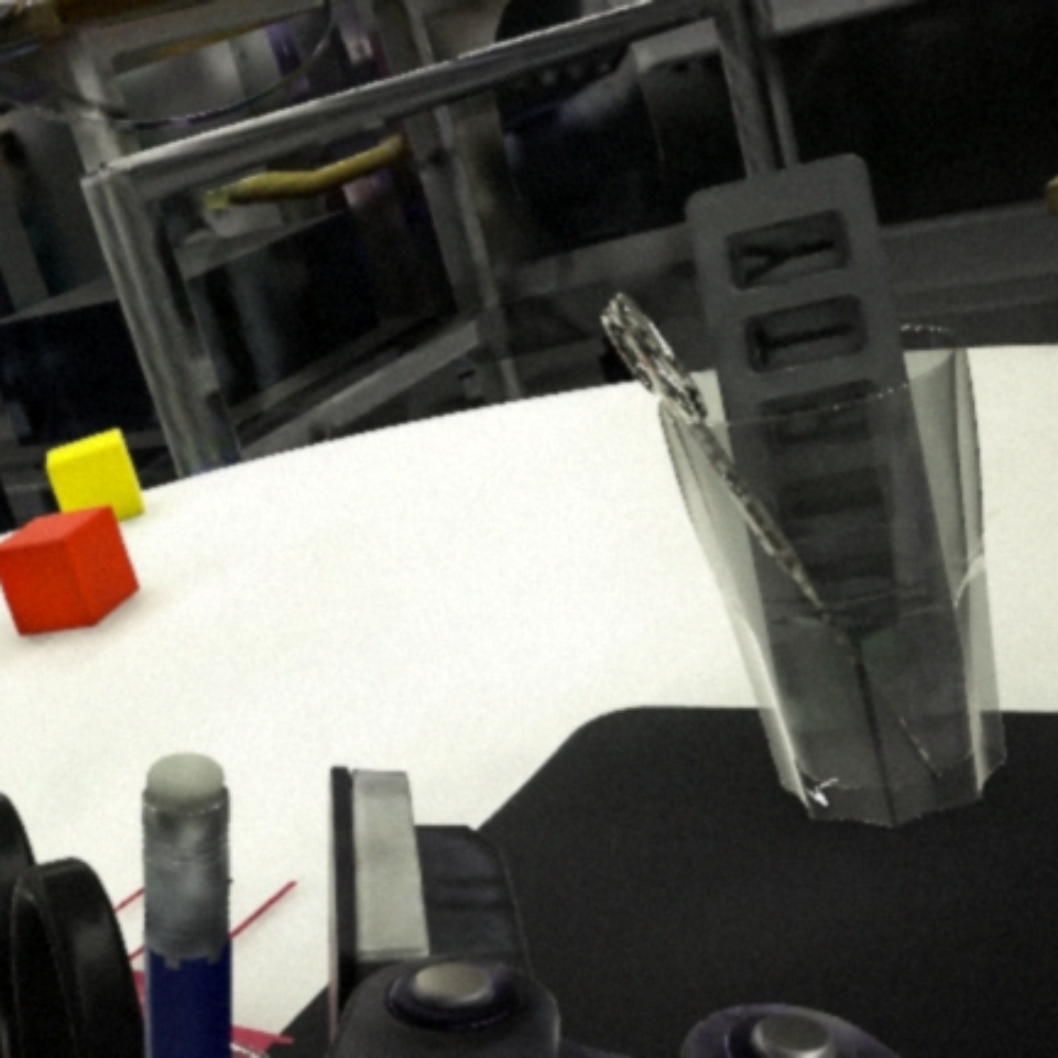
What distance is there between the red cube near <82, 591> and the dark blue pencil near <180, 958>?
~68.5 centimetres

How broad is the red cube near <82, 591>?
~6.8 centimetres

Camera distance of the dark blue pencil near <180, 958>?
~13.4 centimetres

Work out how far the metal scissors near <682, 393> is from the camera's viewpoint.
~41.6 centimetres

